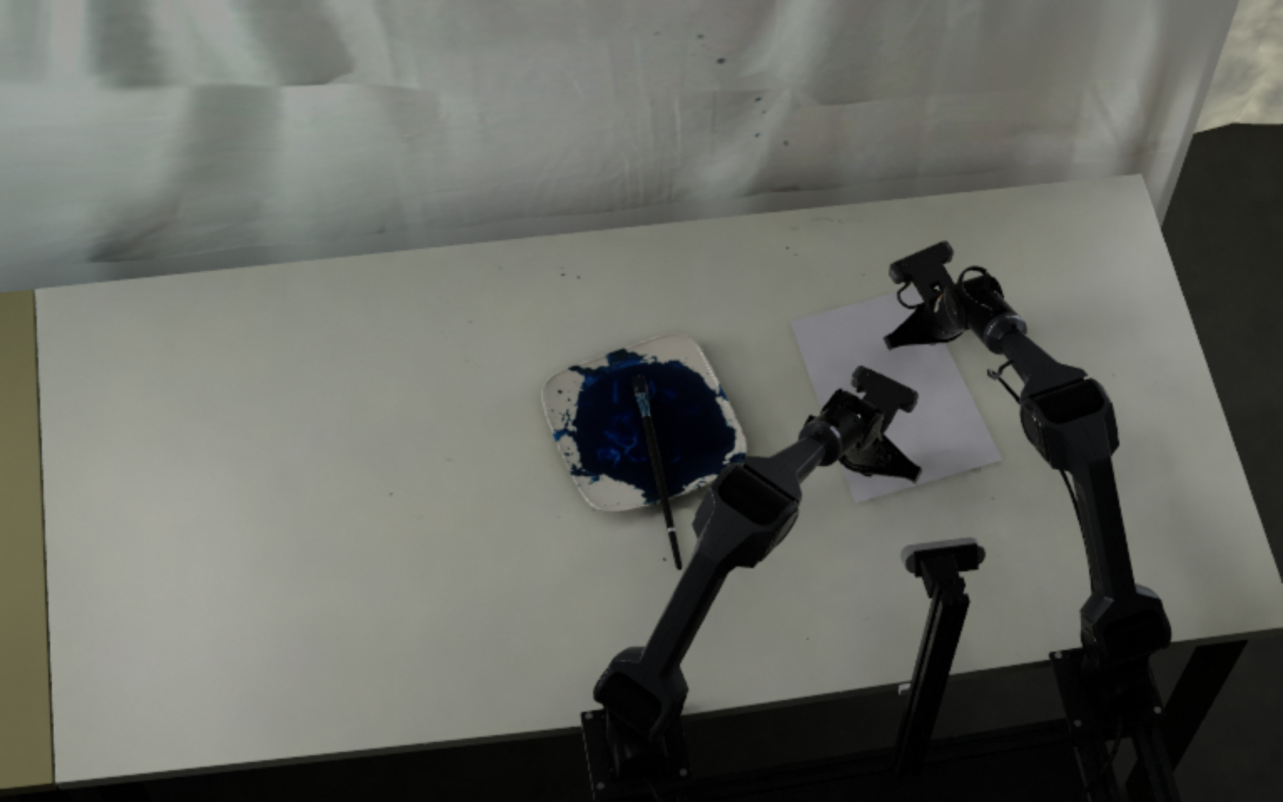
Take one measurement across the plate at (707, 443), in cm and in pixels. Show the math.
Actual size: about 24.0 cm
Edge pixels: (561, 455), (724, 394)
Size in pixels = sqrt((724 - 561)^2 + (455 - 394)^2) = 174 px
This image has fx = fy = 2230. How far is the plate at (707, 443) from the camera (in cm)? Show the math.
Depth = focal length * actual size / size in pixels = 2230 * 24.0 / 174 = 307.6 cm
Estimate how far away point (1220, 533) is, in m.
2.955
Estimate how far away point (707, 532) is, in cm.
254.6
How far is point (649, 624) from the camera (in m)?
2.896
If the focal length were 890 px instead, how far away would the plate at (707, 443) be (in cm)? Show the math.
Depth = focal length * actual size / size in pixels = 890 * 24.0 / 174 = 122.8 cm
